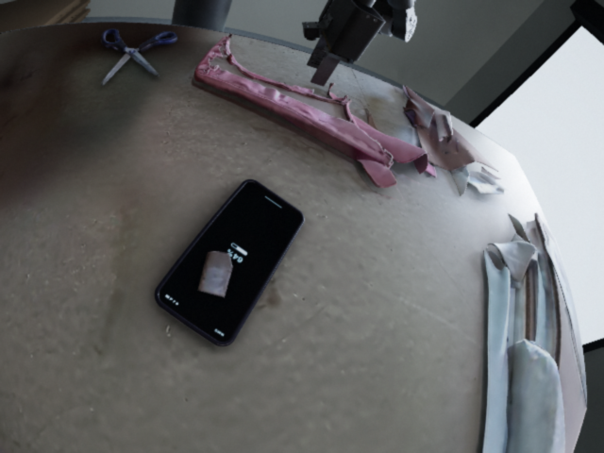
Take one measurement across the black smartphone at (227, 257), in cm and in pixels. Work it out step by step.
Real size: about 8.2 cm
Edge pixels: (196, 236), (267, 284)
Size in pixels = sqrt((267 - 196)^2 + (284 - 236)^2) = 86 px
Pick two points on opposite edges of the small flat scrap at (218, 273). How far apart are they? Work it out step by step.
Real size: about 2.5 cm
Edge pixels: (203, 269), (230, 276)
Size in pixels = sqrt((230 - 203)^2 + (276 - 269)^2) = 28 px
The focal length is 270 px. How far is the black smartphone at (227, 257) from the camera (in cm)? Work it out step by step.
Distance = focal length * real size / size in pixels = 270 * 8.2 / 86 = 25.7 cm
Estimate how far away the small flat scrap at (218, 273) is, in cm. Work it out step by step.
Distance = focal length * real size / size in pixels = 270 * 2.5 / 28 = 24.1 cm
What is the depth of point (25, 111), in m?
0.218
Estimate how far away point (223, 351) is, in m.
0.221
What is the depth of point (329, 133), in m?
0.383
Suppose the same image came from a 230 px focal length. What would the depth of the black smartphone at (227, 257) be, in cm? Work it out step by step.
Distance = focal length * real size / size in pixels = 230 * 8.2 / 86 = 21.9 cm
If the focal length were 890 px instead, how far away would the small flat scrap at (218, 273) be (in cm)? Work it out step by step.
Distance = focal length * real size / size in pixels = 890 * 2.5 / 28 = 79.5 cm
